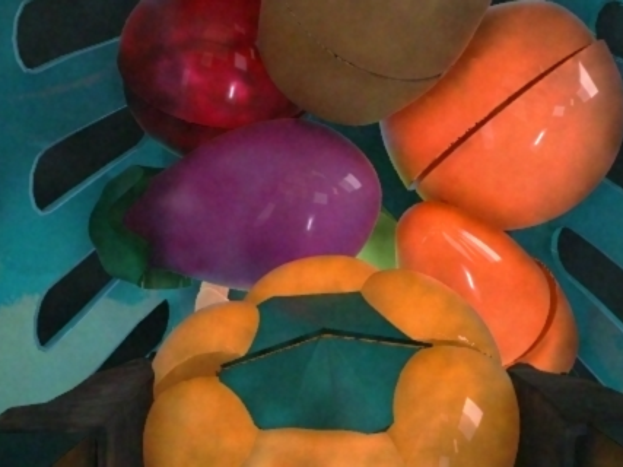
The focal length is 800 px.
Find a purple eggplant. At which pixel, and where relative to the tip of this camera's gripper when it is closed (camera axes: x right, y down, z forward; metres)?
(314, 200), offset (-0.001, -0.029, 0.057)

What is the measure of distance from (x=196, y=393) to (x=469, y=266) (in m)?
0.10

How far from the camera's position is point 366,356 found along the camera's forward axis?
10.1 centimetres

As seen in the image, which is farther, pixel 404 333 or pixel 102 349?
pixel 102 349

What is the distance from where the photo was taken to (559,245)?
0.847ft

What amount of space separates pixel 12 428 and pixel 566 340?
0.16 meters

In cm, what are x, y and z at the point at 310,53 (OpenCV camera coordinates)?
(0.0, -3.7, 16.5)

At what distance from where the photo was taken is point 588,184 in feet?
0.64

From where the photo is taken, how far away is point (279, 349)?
10.4cm

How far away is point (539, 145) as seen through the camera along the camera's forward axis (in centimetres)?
18.0

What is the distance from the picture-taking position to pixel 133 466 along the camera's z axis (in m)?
0.10

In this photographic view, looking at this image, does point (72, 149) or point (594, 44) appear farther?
point (72, 149)

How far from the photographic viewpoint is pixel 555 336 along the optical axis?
0.668ft

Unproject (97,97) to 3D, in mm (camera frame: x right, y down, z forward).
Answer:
(-52, -33, 195)

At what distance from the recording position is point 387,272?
11.6cm

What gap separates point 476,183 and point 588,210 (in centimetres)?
5.5

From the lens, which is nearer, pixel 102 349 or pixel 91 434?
pixel 91 434

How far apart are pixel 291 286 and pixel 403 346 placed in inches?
0.78
